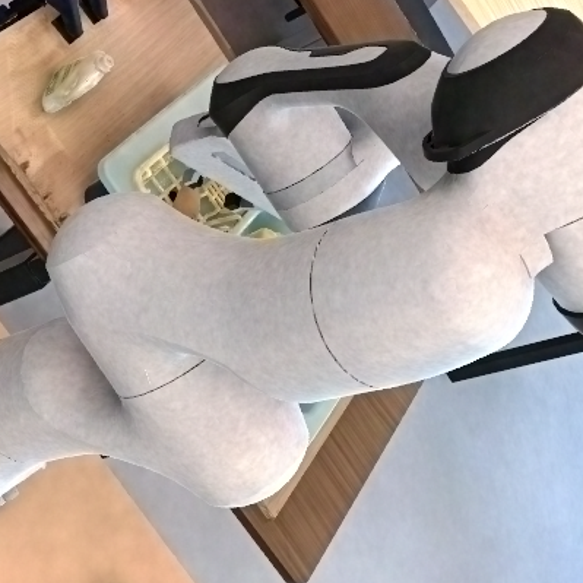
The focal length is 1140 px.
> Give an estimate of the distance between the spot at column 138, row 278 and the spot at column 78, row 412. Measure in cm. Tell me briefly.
Close to 15.9 centimeters.
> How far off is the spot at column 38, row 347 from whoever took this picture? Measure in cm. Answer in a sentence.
I'd estimate 90.2 centimeters.
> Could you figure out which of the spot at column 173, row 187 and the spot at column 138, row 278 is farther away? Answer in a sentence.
The spot at column 173, row 187 is the more distant one.
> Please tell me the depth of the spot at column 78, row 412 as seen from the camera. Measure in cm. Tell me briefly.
88.0 centimeters or so.
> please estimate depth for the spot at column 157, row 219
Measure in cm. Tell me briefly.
Around 79.3 centimeters.
